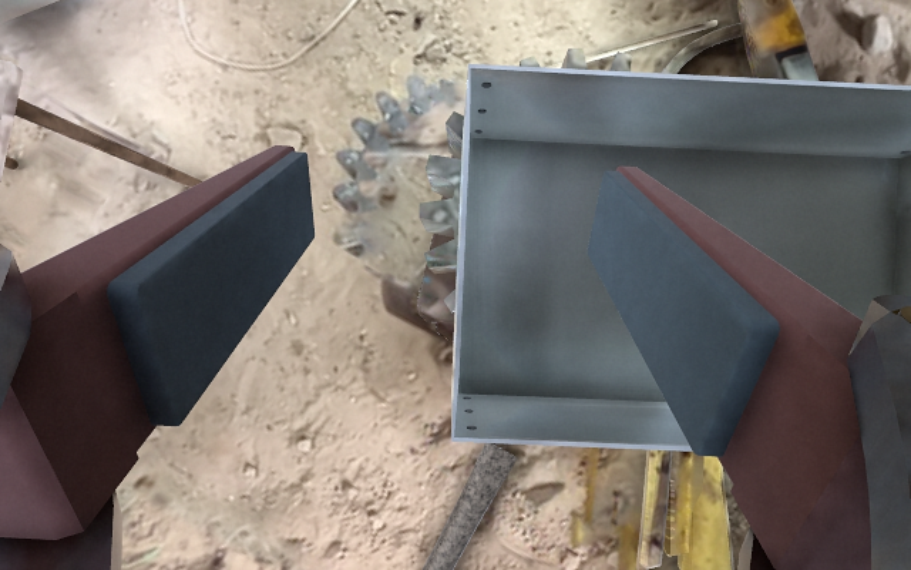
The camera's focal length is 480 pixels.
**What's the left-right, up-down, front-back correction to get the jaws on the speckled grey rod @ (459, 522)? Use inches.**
Looks like 0.0 in to the right, 9.8 in down and 3.6 in forward.

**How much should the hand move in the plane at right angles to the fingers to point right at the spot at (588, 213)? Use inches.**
Jog 1.7 in to the right and 0.8 in down.

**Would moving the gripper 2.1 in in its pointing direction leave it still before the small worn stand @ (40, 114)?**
yep

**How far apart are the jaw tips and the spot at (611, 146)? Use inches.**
Looks like 3.1 in.

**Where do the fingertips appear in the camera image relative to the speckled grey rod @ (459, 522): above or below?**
In the camera image, the fingertips are above the speckled grey rod @ (459, 522).

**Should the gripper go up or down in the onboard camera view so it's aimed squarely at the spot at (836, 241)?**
I'd say down.

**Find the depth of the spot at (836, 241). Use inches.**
Depth: 6.4 in.

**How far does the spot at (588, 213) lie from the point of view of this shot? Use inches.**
6.3 in or so.

